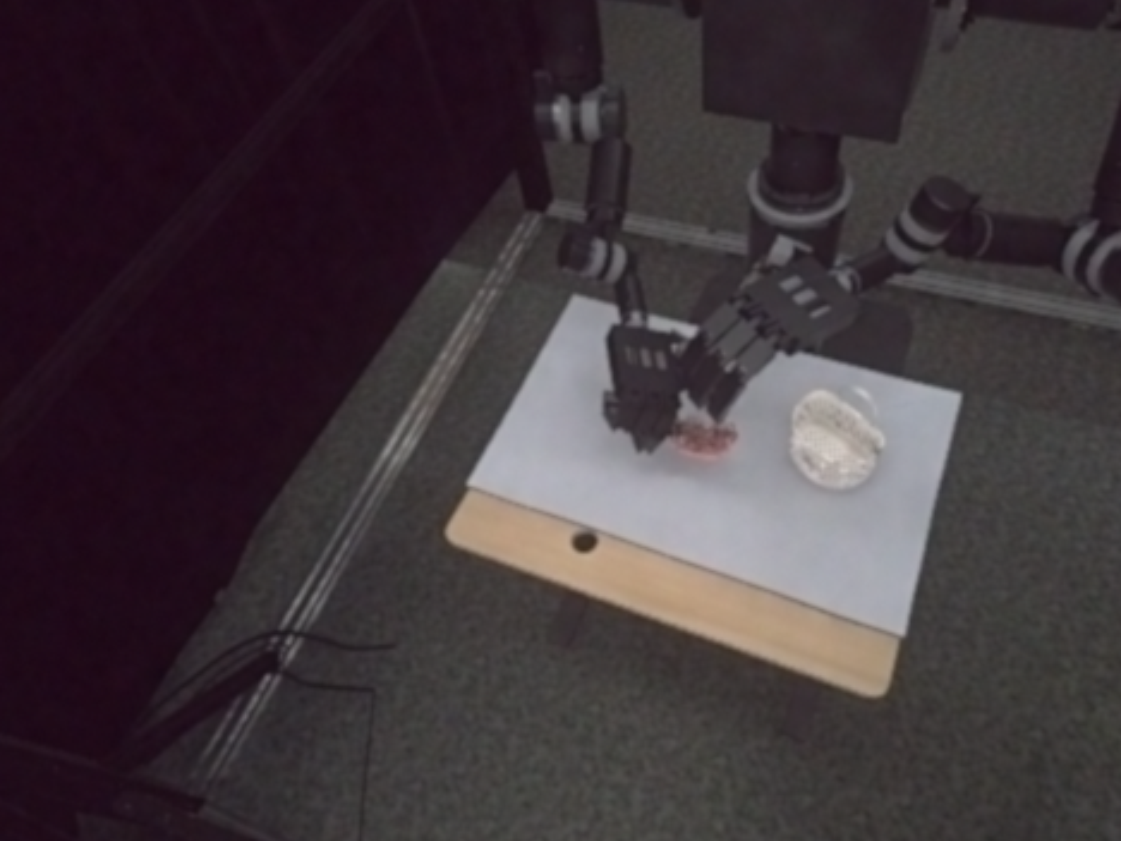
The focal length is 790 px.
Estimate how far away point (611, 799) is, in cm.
179.1
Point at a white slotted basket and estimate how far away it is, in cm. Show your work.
Position in the image: (834, 434)
Opposite edges: (837, 392), (837, 488)
Size in the image = 488 - 392 = 96 px
Physical size ≈ 16.7 cm
Distance = focal length * physical size / size in the image = 790 * 16.7 / 96 = 137.4 cm
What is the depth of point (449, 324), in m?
2.62
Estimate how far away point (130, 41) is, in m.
1.51
